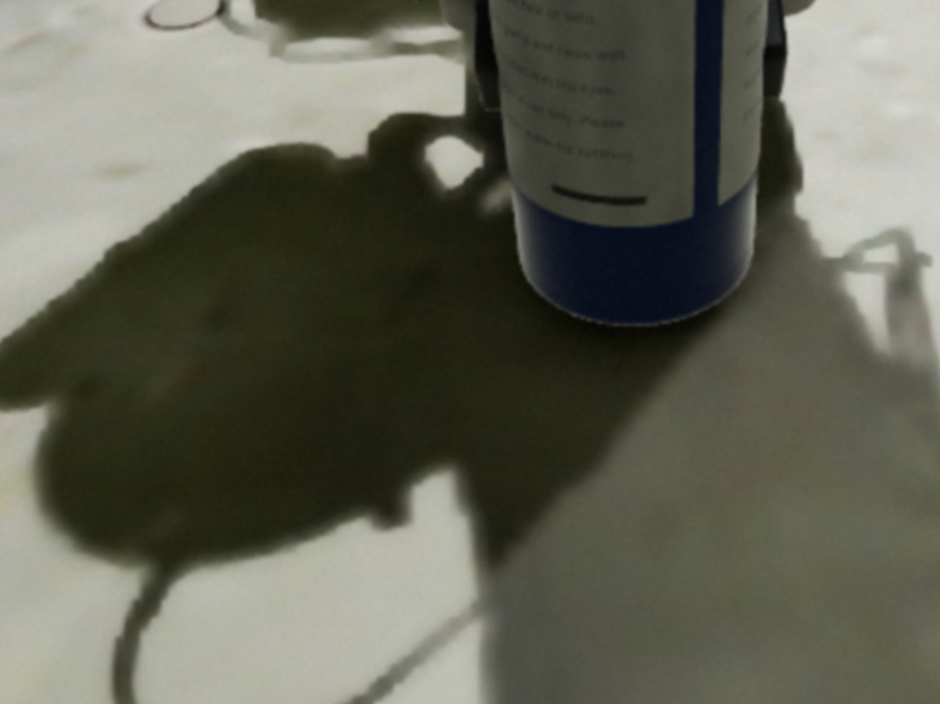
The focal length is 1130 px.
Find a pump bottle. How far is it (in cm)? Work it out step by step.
Position in the image: (593, 17)
Edge pixels: (493, 34), (765, 34)
Span in pixels = 765 - 493 = 272 px
True span ≈ 6.8 cm
Distance = focal length * true span / span in pixels = 1130 * 6.8 / 272 = 28.2 cm
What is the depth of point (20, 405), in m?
0.322
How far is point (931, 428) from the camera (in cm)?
28.7
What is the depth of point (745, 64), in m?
0.282
